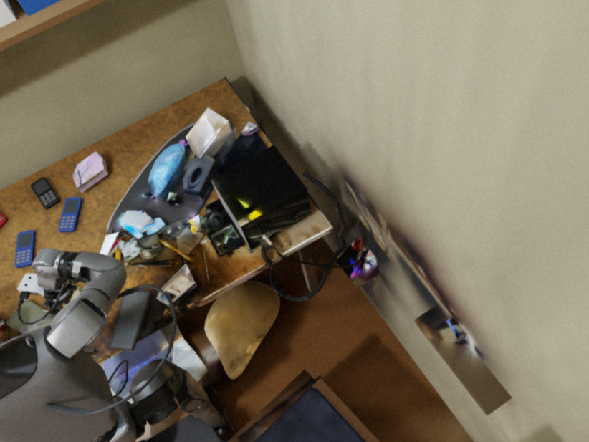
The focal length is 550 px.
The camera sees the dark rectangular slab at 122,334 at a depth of 1.4 meters.
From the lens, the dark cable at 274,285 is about 1.5 meters away.
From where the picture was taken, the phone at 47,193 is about 1.6 meters away.
